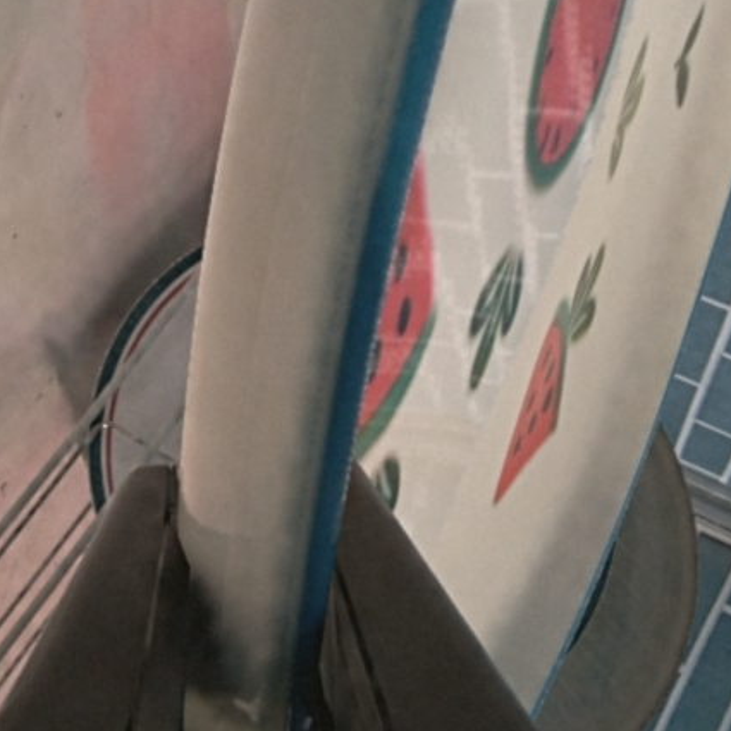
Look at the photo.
Query: Quick one: depth of pixel <195, 702>?
Result: Approximately 78 mm.
Query: How far back from the lens is pixel <508, 4>?
Result: 117 mm or so.
Query: i need the depth for pixel <105, 212>
Result: Somewhere near 378 mm.
Query: closer to camera: pixel <43, 6> or pixel <718, 391>?
Result: Pixel <43, 6> is closer.
Query: What's the camera's distance to pixel <331, 429>?
Result: 60 mm from the camera.
Query: Let me know the depth of pixel <716, 229>.
Result: Roughly 247 mm from the viewpoint.
Query: I need the actual distance from pixel <195, 702> to pixel <43, 6>, not the on-screen one.
Result: 267 mm or so.
